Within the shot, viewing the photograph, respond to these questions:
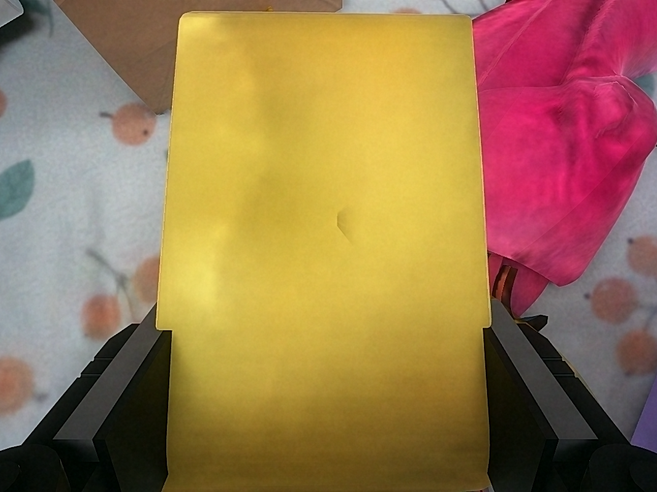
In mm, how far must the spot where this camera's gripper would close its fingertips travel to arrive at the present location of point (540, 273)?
133

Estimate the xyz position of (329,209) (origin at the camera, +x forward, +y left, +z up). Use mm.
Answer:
(76, 0, 7)

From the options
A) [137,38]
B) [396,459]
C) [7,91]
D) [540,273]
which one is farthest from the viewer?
[7,91]

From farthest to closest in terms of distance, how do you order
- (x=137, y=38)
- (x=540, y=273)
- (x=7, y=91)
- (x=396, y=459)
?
(x=7, y=91) → (x=540, y=273) → (x=137, y=38) → (x=396, y=459)

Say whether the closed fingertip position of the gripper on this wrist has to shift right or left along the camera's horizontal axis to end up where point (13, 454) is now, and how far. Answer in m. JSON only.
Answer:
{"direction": "left", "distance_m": 0.038}

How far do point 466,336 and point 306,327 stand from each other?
0.03m

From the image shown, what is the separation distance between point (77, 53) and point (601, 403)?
0.990 feet

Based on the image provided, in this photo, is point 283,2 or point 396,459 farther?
point 283,2

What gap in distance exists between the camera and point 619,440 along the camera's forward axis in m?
0.06

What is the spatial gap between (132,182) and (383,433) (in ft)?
0.58

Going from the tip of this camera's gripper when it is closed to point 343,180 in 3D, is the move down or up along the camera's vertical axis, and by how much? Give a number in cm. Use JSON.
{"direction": "up", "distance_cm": 3.3}

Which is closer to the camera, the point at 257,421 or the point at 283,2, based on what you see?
the point at 257,421

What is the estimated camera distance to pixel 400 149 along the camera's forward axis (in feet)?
0.26

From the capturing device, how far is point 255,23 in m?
0.08

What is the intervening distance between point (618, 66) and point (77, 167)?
0.820 feet

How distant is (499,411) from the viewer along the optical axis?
6.5 centimetres

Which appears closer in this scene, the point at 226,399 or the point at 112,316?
the point at 226,399

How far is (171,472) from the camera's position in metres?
0.07

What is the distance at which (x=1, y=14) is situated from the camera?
190 millimetres

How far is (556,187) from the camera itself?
0.15 m

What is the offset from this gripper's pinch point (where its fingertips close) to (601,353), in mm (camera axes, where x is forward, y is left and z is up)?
(97, -125, -29)

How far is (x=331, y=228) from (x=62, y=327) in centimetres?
17.0

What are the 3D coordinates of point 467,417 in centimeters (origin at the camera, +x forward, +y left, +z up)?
(7.0, -2.4, -3.0)

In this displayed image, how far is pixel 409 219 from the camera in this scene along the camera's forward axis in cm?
7.6

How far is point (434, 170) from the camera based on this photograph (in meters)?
0.08

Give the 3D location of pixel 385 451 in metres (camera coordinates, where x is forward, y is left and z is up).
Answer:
(0.070, -0.010, -0.035)

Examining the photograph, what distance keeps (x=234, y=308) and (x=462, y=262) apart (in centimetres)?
4.2
